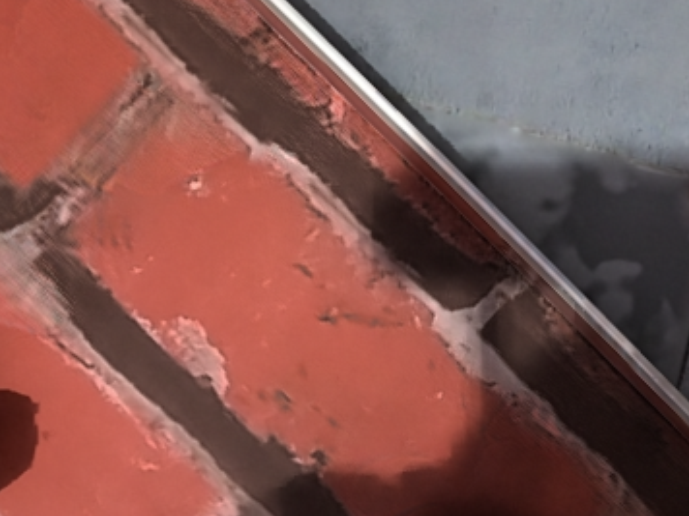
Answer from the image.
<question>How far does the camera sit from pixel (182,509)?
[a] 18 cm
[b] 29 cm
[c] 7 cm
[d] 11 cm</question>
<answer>a</answer>
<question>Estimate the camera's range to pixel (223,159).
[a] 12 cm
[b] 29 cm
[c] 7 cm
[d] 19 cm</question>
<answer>d</answer>
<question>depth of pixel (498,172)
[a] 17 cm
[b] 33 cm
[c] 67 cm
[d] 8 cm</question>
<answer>a</answer>
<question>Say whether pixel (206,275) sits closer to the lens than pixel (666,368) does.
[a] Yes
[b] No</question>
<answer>b</answer>
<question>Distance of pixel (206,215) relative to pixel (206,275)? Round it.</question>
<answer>2 cm</answer>
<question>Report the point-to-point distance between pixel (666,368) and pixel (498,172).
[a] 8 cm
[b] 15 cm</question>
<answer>a</answer>
